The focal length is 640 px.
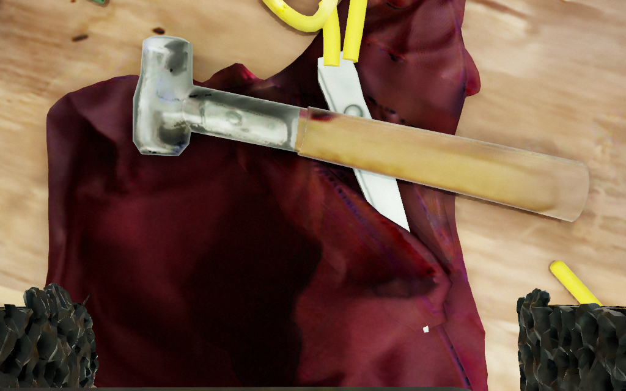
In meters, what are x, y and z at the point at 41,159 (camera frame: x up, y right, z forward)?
(0.019, -0.143, 0.339)

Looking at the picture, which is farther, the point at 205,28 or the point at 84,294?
the point at 205,28

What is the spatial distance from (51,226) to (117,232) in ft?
0.120

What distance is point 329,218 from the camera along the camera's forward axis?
0.334 metres

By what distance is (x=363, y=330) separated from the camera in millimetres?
328

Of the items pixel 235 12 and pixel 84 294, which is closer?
pixel 84 294

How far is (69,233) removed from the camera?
330 millimetres

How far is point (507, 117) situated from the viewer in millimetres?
358

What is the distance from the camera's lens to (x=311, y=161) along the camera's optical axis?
336 mm

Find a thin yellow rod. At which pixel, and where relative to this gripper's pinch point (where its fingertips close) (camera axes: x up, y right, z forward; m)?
(573, 281), offset (-0.021, 0.141, 0.233)

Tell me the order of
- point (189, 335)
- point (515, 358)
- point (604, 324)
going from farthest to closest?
point (515, 358) → point (189, 335) → point (604, 324)

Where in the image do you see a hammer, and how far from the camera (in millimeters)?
(154, 130), 304 millimeters

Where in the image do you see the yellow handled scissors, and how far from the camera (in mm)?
(345, 97), 344 mm

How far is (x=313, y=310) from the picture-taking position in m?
0.326

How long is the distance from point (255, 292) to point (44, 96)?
154 millimetres

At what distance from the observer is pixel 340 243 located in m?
0.334

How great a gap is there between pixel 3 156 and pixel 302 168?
158mm

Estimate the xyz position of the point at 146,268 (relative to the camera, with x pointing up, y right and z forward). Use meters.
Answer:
(-0.037, -0.084, 0.323)

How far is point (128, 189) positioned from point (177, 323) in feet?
0.238

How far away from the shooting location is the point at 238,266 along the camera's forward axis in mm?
328
